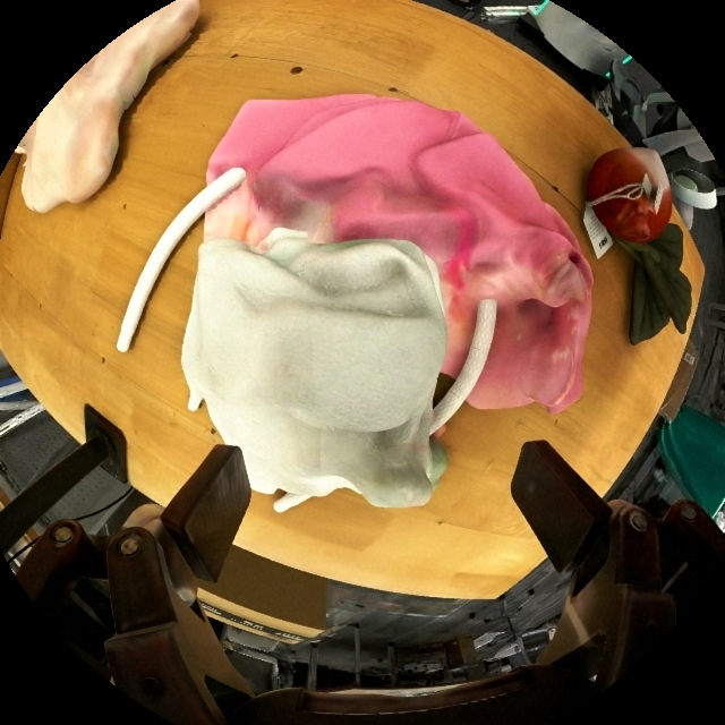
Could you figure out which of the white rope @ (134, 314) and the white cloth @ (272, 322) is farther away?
white rope
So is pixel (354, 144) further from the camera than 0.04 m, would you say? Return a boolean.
true
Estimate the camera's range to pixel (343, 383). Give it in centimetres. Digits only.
11.1
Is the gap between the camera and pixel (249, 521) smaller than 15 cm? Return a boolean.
false
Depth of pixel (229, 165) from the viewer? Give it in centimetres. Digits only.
13.9
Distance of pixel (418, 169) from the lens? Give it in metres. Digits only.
0.104
